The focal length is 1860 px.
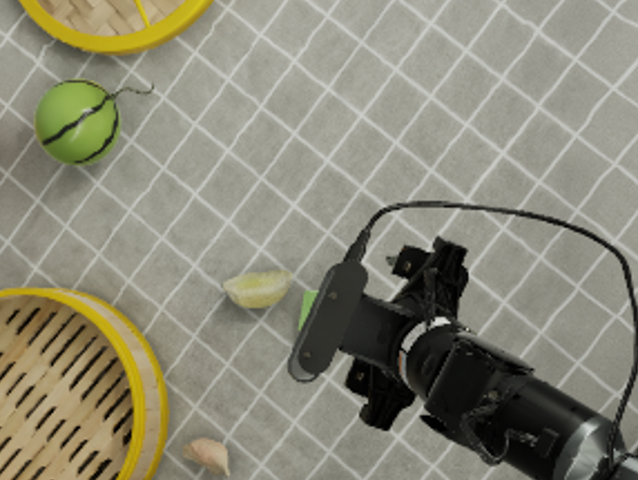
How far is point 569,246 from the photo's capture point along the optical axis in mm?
1506

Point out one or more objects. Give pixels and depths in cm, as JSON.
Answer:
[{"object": "pale yellow green dumpling", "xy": [259, 284], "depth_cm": 156.3}, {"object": "green toy watermelon", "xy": [61, 112], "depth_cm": 156.4}]

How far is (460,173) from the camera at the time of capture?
1536 mm

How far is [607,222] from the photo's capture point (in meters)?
1.498

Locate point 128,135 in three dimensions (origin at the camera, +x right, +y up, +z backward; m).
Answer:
(-0.167, 0.091, -1.625)

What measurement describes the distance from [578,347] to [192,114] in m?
0.388

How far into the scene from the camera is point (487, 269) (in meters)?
1.525

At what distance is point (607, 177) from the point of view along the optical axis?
1500 mm

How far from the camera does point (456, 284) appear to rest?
1333 millimetres

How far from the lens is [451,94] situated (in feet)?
5.058

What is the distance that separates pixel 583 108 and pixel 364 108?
0.183 meters

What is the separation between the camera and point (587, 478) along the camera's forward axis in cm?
112.9

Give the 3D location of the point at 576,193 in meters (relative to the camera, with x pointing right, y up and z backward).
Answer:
(0.207, 0.037, -1.507)
